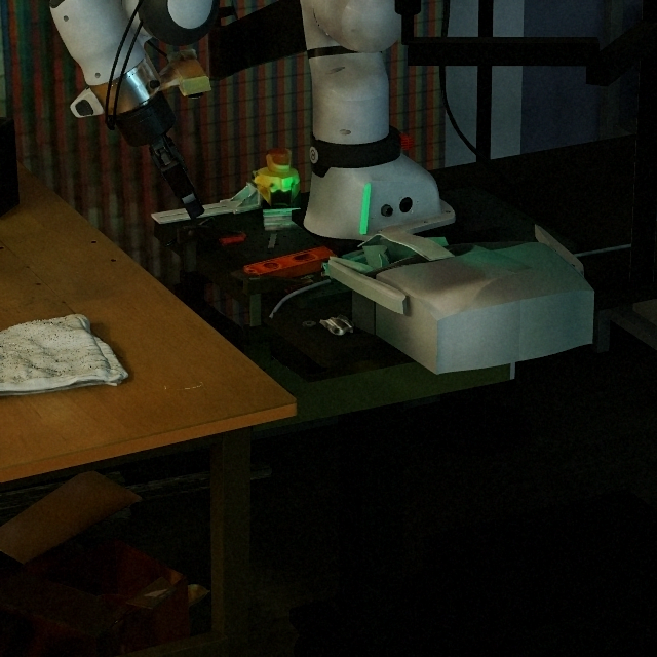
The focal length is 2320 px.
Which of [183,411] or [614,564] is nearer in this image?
[183,411]

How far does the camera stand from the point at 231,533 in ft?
9.613

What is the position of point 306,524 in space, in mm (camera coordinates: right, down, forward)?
(-42, 371, 4407)

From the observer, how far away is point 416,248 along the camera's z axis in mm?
3156

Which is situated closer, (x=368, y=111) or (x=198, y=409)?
(x=198, y=409)

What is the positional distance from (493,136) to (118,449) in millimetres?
2182

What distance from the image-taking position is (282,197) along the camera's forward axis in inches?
139.79

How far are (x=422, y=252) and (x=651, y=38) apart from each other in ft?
1.380

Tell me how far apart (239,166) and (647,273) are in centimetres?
121.9

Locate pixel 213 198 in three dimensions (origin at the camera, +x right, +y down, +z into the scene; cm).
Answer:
(-21.5, -24.2, 432.7)

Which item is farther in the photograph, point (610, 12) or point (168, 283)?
point (610, 12)

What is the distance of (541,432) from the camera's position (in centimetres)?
477.0

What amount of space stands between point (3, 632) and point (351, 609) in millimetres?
596

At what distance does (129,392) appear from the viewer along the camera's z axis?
2871 millimetres

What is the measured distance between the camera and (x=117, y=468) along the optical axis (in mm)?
4632

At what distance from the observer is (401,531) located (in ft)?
11.734

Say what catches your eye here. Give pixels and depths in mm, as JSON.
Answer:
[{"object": "speckled towel", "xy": [26, 361], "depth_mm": 2920}, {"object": "large white angular shell", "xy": [406, 275], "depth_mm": 3091}, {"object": "small crumpled silvery wrapper", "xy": [339, 326], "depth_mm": 3157}]

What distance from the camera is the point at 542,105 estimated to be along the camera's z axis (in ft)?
16.094
